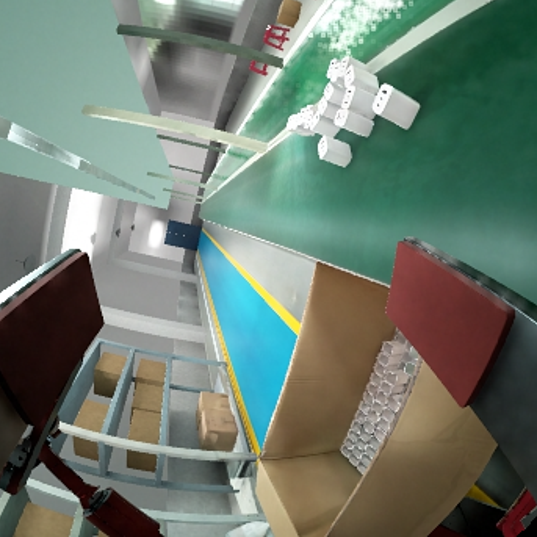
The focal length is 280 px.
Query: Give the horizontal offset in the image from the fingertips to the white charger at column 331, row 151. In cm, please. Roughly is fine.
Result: Right by 16 centimeters.
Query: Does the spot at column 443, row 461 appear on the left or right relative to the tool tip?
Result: Right.
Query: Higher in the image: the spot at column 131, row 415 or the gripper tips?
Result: The gripper tips.
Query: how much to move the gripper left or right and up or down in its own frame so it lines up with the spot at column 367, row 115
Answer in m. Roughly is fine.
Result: Right by 0.21 meters, then up by 0.11 meters.
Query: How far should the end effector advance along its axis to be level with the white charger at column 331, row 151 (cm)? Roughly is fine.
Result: 41 centimeters.
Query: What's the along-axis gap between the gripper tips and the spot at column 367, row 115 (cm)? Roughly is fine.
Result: 37 centimeters.
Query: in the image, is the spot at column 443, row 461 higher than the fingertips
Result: No.
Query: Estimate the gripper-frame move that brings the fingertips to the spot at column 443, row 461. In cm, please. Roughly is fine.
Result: Right by 27 centimeters, then down by 31 centimeters, then forward by 6 centimeters.
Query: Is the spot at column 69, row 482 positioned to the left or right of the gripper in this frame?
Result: Left.
